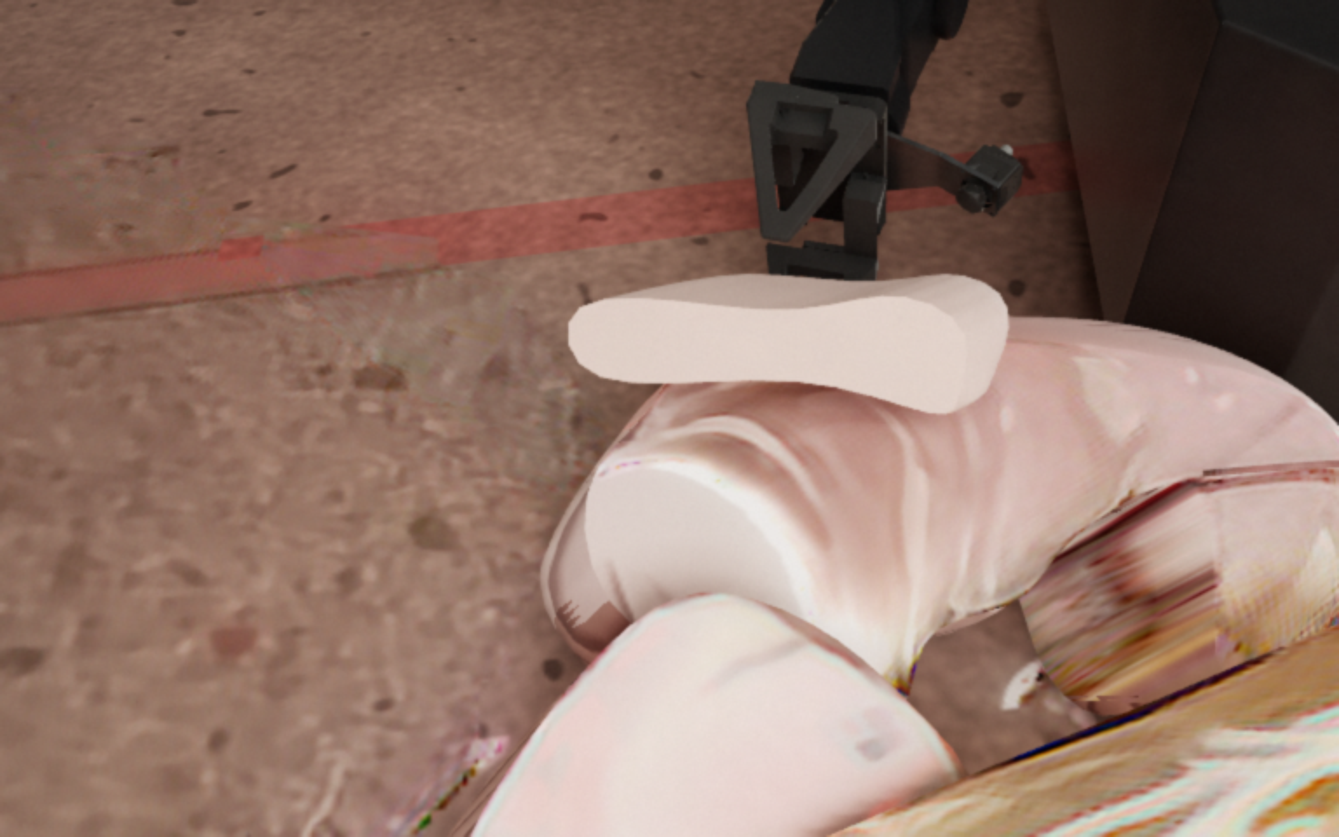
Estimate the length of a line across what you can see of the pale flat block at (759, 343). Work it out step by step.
Physical size ~ 19.3 cm
Edges: (568, 343), (1005, 343)
Size in pixels = 1005 - 568 = 437 px
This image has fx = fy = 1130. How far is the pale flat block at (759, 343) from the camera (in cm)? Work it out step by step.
Distance from the camera = focal length * physical size / size in pixels = 1130 * 19.3 / 437 = 49.9 cm
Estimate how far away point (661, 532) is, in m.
0.500
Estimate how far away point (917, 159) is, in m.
0.628
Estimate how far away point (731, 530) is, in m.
0.494
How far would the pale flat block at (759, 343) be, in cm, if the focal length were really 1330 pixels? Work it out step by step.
Distance from the camera = focal length * physical size / size in pixels = 1330 * 19.3 / 437 = 58.7 cm
